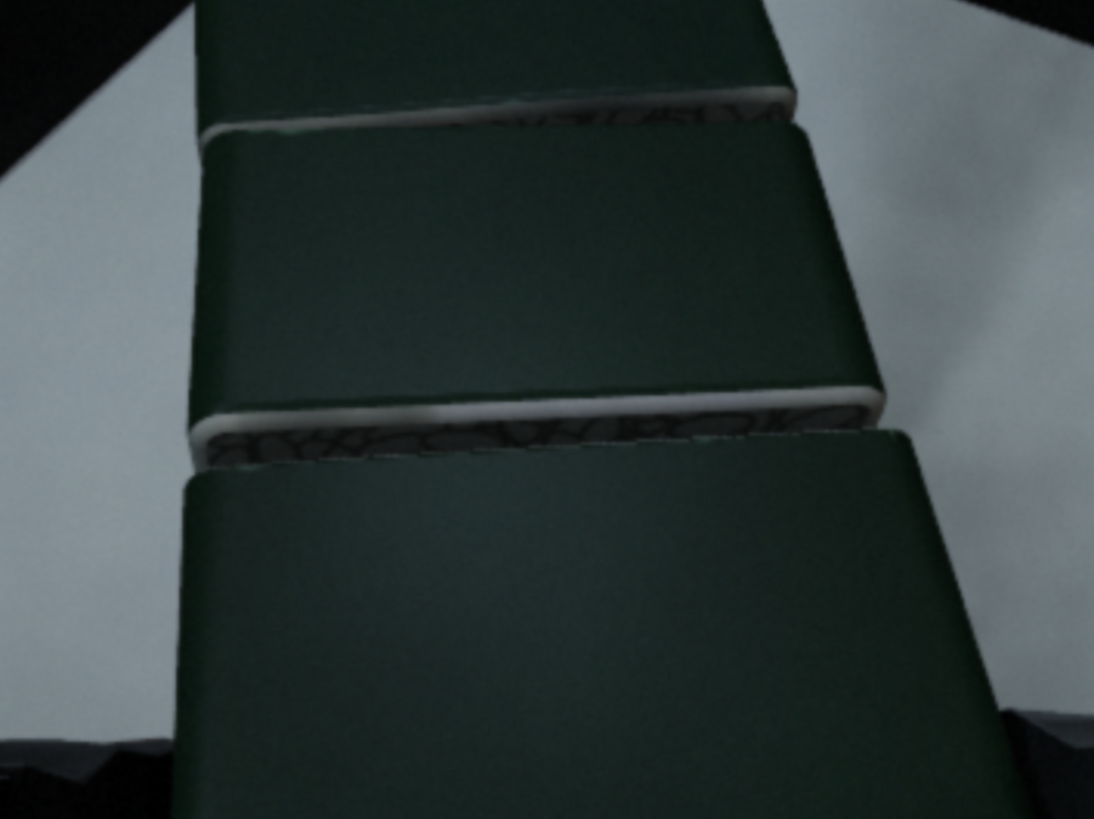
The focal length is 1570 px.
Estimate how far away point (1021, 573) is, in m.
0.259
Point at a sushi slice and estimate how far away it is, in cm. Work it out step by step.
Pixel: (557, 721)
Opposite edges: (173, 799), (1007, 729)
Size in the image = sqrt((1007 - 173)^2 + (799 - 729)^2) = 837 px
Real size: about 3.6 cm
Depth = focal length * real size / size in the image = 1570 * 3.6 / 837 = 6.8 cm
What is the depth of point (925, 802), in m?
0.066
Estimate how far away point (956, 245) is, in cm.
30.5
